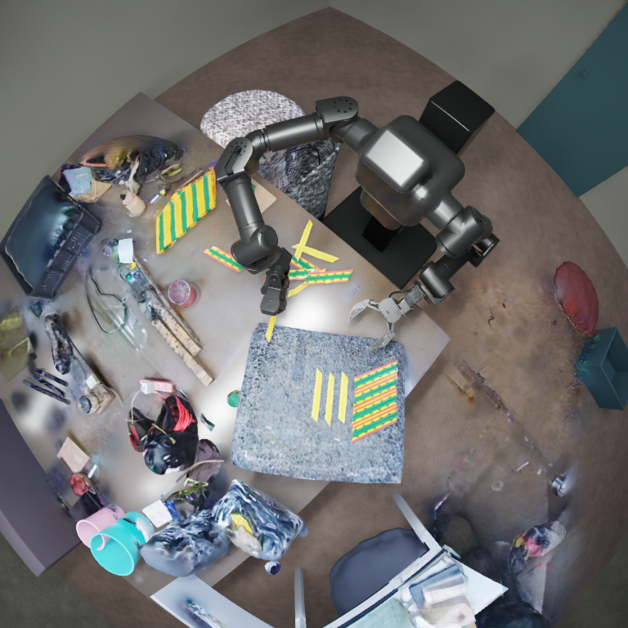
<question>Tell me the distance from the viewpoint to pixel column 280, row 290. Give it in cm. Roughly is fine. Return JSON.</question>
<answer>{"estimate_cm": 90}</answer>
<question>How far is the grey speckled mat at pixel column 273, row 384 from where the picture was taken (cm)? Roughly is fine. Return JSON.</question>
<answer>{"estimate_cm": 107}</answer>
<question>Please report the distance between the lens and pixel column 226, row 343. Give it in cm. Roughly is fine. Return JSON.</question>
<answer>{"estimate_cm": 117}</answer>
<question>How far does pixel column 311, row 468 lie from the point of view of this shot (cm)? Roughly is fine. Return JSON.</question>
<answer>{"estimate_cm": 95}</answer>
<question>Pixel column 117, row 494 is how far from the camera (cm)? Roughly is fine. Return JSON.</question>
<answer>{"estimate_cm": 105}</answer>
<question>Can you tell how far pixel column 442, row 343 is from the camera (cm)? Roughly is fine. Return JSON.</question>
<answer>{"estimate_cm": 121}</answer>
